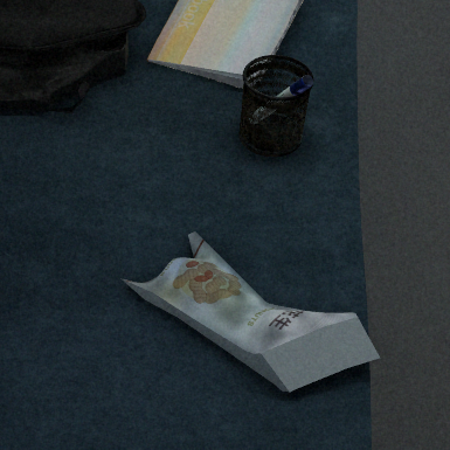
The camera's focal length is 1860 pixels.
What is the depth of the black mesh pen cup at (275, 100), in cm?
235.7
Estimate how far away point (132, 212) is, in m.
2.238
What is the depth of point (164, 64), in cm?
244.9
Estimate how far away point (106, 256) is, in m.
2.177
